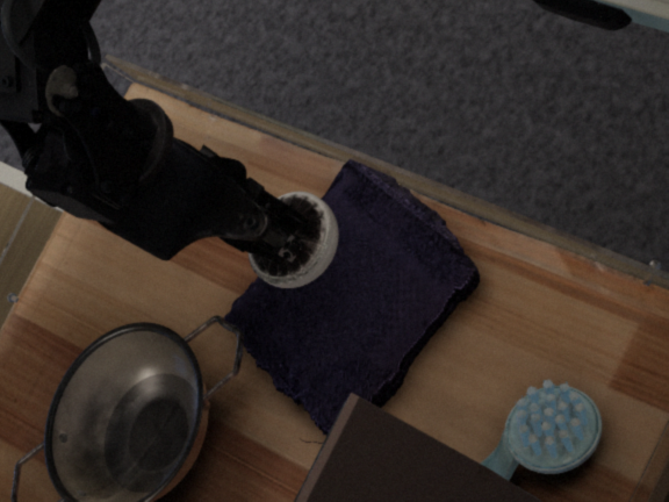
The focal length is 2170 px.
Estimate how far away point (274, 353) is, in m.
1.04
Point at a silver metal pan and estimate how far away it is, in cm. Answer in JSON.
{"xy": [145, 392], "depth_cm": 108.3}
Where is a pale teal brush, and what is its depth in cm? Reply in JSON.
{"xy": [536, 422], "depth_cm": 91.8}
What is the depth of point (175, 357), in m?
1.07
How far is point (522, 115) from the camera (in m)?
1.78
